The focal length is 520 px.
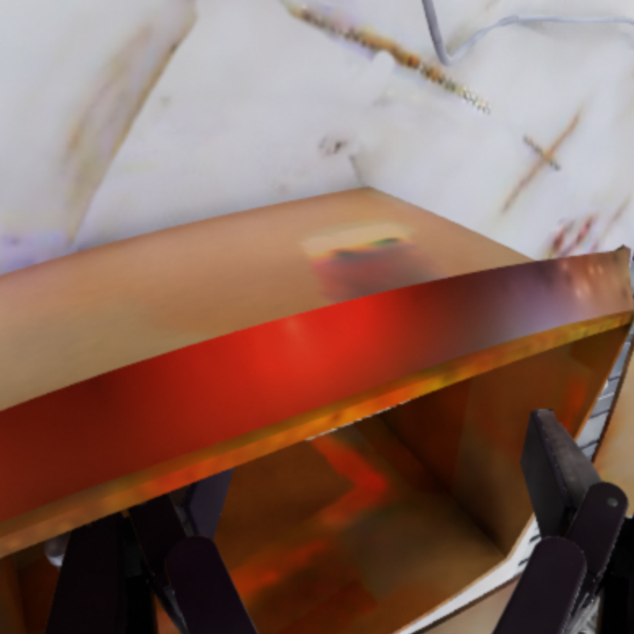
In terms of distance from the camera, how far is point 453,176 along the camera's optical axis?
24.6cm

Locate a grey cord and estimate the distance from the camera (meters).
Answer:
(439, 43), 0.163 meters

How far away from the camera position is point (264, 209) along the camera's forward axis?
0.204 m

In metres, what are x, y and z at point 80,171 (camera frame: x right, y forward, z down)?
(-0.086, 0.170, -0.052)

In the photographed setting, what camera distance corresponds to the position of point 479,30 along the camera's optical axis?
0.711 ft

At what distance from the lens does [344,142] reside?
21.3 cm

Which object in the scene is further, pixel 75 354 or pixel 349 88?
pixel 349 88

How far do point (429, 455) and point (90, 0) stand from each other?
226 mm

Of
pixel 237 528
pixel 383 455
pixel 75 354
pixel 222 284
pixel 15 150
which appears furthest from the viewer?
pixel 383 455

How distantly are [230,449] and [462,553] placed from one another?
5.86 inches

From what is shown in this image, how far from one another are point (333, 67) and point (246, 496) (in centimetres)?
18.5

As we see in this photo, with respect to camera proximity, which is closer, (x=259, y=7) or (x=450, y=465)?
(x=259, y=7)

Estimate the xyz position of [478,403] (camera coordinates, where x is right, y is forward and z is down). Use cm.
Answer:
(5.8, 18.0, 3.1)

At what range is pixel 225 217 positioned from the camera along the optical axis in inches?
7.79

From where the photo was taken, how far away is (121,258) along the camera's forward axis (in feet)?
0.542

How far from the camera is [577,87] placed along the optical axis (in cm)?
25.9

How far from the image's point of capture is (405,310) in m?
0.089

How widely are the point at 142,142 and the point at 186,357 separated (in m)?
0.131
